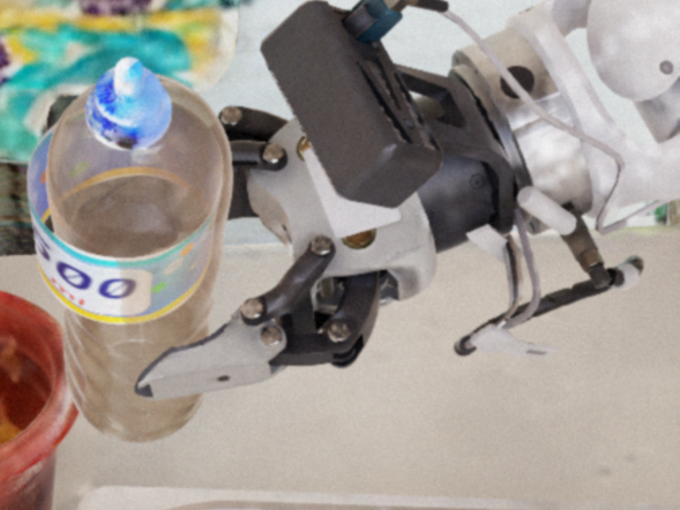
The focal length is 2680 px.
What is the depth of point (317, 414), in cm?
121.3
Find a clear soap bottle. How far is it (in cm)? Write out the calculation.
Location: (126, 154)
Edge pixels: (35, 237), (221, 261)
Apparent span = sqrt((221 - 35)^2 + (261 - 237)^2) = 188 px
Real span: about 6.6 cm
Distance from the camera = focal length * real span / apparent span = 2680 * 6.6 / 188 = 94.1 cm
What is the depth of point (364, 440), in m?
1.196
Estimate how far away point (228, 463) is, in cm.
119.3
